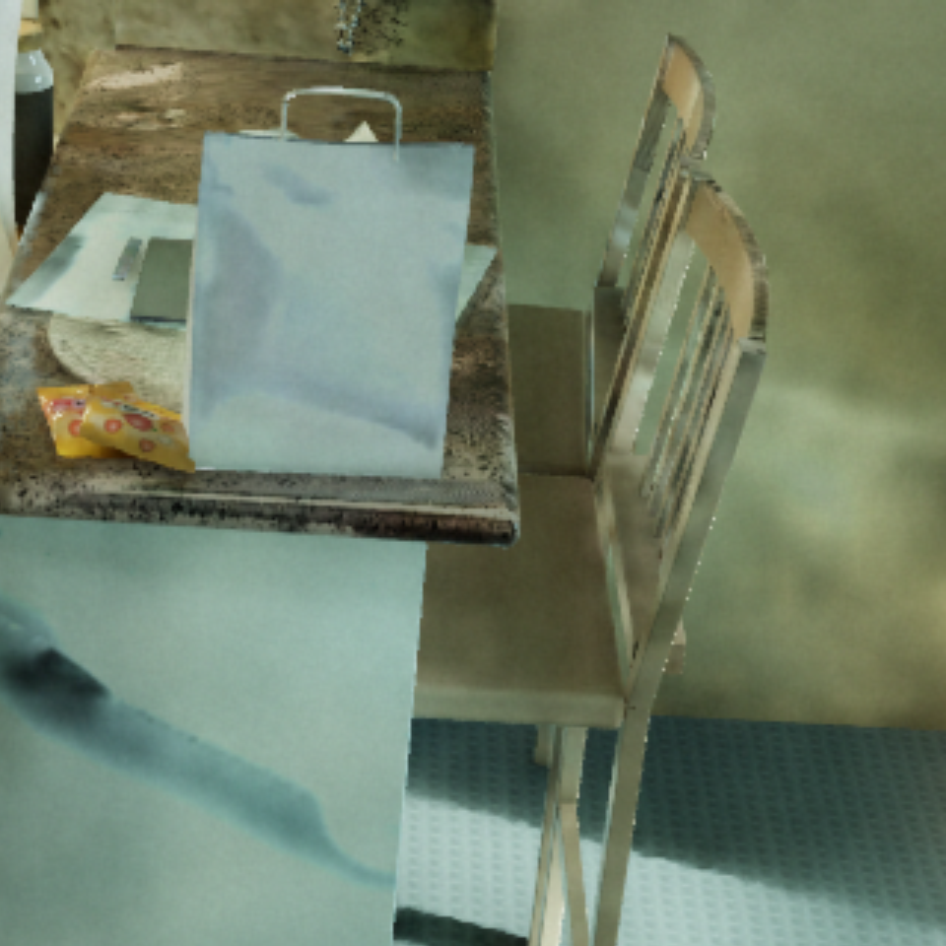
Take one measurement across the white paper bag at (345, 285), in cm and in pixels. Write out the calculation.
Real size ~ 22.1 cm
Opposite edges: (189, 271), (457, 295)
Size in the image = sqrt((457 - 189)**2 + (295 - 271)**2) = 269 px
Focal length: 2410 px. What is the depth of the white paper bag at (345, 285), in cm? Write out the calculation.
Distance = focal length * real size / size in the image = 2410 * 22.1 / 269 = 198.0 cm
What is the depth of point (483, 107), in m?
2.937
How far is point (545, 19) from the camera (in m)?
3.039
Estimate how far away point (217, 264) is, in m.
1.969
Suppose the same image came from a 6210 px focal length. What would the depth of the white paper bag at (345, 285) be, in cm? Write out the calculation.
Distance = focal length * real size / size in the image = 6210 * 22.1 / 269 = 510.2 cm
